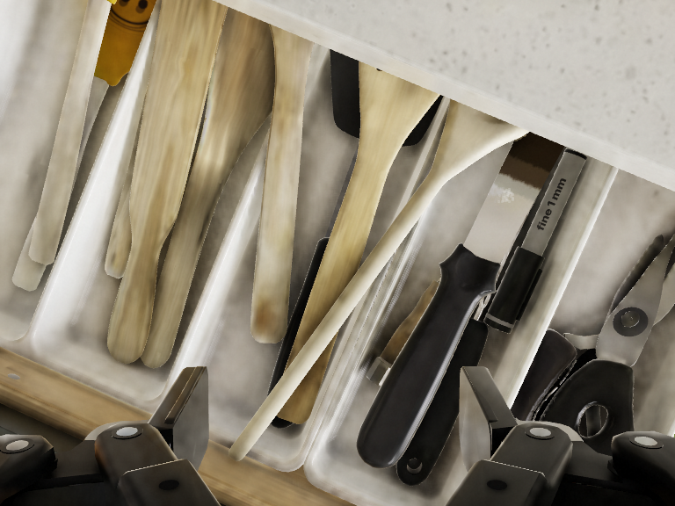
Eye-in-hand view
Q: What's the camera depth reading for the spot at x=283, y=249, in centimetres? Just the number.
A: 44
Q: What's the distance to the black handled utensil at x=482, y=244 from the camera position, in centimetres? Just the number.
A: 41
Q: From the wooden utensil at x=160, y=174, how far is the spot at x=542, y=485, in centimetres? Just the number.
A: 37
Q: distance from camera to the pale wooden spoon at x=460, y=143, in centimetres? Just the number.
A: 40
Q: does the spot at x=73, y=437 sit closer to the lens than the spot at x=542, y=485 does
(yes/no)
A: No.
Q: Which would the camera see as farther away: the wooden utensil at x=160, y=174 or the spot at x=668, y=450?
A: wooden utensil at x=160, y=174
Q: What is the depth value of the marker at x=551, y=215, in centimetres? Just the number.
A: 44
